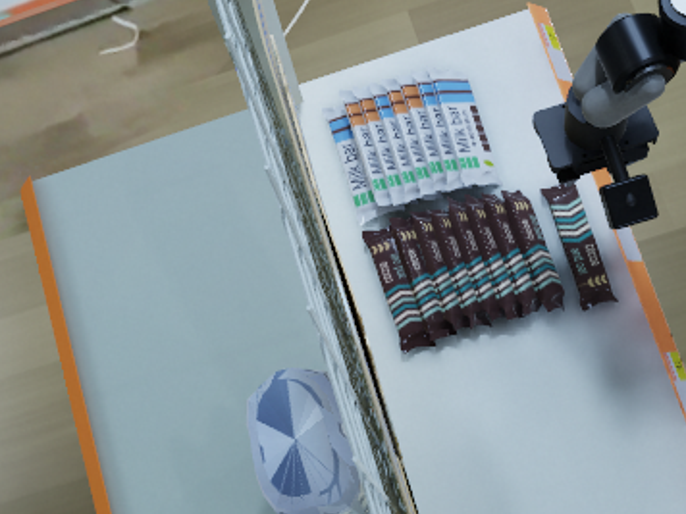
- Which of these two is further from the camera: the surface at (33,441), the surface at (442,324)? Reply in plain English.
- Of the two, the surface at (33,441) and the surface at (442,324), the farther is the surface at (33,441).
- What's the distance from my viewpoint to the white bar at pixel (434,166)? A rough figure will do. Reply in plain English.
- The estimated depth of the white bar at pixel (434,166) from the camera is 1.2 meters.
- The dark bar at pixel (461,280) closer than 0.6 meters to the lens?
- no
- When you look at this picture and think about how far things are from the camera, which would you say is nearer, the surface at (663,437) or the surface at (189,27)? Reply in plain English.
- Between the surface at (663,437) and the surface at (189,27), the one that comes first in depth is the surface at (663,437).
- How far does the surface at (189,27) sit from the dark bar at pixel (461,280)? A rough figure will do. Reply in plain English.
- The real-world distance between the dark bar at pixel (461,280) and the surface at (189,27) is approximately 1.4 meters.
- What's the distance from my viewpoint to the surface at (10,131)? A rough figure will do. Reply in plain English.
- The distance between the lens and the surface at (10,131) is 2.4 meters.
